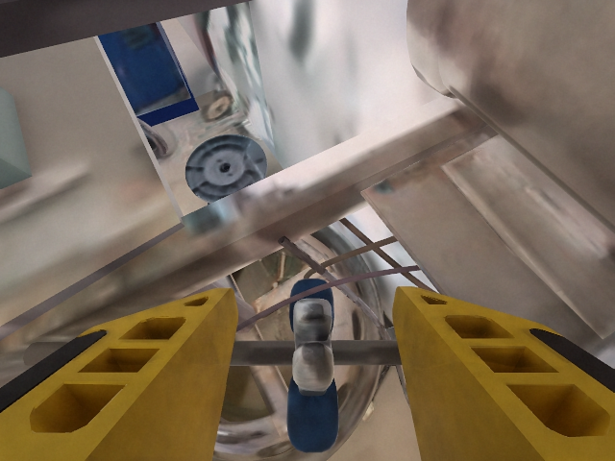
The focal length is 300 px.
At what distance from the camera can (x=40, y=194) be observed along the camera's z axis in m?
0.141

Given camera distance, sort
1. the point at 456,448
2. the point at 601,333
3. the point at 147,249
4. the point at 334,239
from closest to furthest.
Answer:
the point at 456,448, the point at 601,333, the point at 147,249, the point at 334,239

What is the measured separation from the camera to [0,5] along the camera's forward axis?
0.068m

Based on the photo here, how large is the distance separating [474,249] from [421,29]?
0.265 feet

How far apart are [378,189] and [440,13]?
6.5 centimetres

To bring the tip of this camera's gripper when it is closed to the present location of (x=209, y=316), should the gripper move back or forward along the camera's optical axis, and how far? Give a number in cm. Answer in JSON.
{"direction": "back", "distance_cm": 2.1}

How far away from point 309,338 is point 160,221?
0.282 feet

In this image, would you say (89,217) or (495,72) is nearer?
(495,72)

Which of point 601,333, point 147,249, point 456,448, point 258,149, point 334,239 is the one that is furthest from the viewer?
point 258,149

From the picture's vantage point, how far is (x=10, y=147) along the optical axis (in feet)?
0.465

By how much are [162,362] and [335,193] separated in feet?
0.330

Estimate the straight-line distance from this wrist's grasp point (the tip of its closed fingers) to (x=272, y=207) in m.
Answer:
0.055

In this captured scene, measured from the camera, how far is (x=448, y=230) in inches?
4.89

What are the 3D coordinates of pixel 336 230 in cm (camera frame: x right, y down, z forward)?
(7.6, 0.1, 78.7)

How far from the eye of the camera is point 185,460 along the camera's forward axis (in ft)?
0.213

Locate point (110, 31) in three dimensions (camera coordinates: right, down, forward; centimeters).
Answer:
(-5.3, -5.4, 8.2)

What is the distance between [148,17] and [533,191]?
0.493ft

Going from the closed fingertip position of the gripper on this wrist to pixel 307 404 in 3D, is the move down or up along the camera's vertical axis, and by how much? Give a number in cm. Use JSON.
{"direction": "down", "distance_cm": 4.2}

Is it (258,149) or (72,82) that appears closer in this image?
(72,82)

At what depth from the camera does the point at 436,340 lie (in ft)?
0.216

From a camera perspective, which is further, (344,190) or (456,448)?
(344,190)

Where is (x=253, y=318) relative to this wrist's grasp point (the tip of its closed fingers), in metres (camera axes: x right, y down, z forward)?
(-0.025, 0.015, 0.031)

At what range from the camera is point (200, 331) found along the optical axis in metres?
0.071

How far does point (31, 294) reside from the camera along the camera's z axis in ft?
0.401

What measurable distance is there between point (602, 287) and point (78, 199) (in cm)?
21.8

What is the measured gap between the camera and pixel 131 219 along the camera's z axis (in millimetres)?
135

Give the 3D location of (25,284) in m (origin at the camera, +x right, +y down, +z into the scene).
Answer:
(-0.115, 0.022, 0.124)
